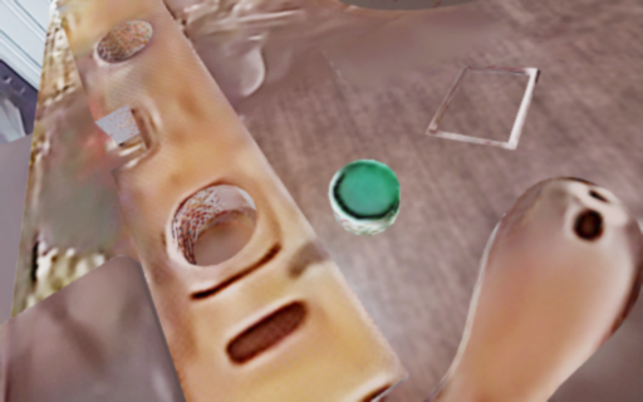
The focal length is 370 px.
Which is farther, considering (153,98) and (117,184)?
(153,98)

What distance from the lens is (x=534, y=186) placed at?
0.128m

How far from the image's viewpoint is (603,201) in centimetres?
12.1

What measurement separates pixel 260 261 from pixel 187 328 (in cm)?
3.2

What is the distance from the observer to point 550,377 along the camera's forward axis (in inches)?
3.92

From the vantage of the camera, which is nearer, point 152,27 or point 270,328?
point 270,328

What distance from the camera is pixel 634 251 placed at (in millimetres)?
112

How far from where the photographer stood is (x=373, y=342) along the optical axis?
0.360 ft

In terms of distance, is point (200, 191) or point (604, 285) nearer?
point (604, 285)

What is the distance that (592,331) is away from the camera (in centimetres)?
10.3

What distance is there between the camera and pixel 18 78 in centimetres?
111.3

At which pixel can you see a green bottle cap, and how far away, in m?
(358,192), 0.145 m

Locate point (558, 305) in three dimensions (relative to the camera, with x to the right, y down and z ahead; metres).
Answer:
(0.068, 0.030, 0.107)

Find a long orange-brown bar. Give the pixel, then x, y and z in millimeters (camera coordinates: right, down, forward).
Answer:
[317, 352], at (-1, 45, 111)

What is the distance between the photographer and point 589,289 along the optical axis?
10.8 centimetres

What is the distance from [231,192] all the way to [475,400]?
0.362 ft

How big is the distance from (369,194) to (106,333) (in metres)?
0.112

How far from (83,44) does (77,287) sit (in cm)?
14.8

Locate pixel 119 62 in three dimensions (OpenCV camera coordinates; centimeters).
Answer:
(-10.9, -7.5, 20.2)
